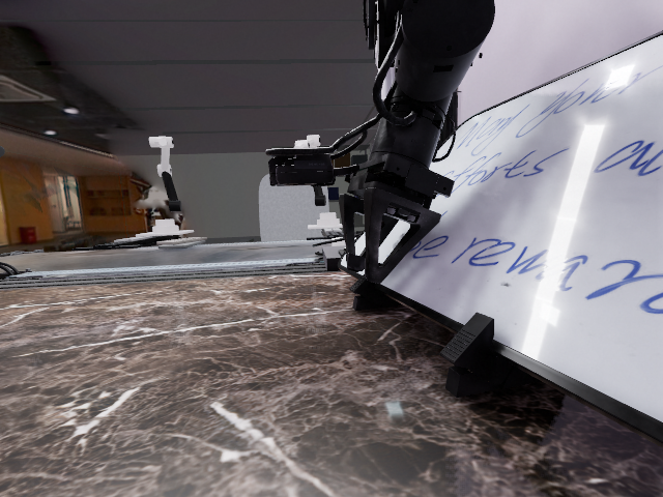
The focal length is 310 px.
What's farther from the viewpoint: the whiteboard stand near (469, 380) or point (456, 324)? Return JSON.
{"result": "point (456, 324)"}

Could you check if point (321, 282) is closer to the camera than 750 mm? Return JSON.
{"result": true}

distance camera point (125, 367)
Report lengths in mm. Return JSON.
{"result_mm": 208}

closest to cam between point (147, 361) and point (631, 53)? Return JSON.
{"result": "point (147, 361)"}

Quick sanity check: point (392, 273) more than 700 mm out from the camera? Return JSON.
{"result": false}

